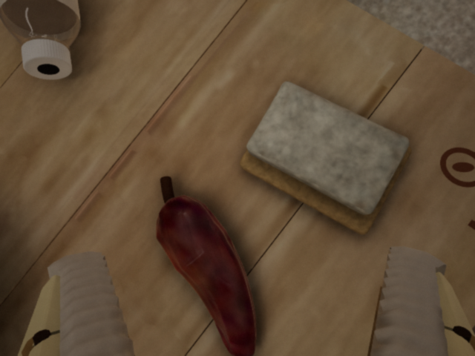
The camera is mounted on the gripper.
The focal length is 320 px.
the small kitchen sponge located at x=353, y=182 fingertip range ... 0.143 m
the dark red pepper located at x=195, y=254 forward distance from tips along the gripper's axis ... 0.103 m
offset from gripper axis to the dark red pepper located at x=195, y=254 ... left 0.034 m; down 0.053 m
